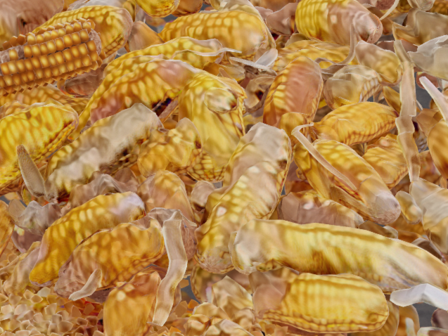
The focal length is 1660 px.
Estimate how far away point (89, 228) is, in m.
0.98
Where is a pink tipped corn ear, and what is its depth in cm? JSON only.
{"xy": [312, 11], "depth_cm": 115.3}
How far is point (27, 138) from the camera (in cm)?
103.6
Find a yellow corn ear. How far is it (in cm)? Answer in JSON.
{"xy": [39, 137], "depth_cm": 103.7}
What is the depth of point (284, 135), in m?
1.02
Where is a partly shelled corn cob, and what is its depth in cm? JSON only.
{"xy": [24, 56], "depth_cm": 111.3}
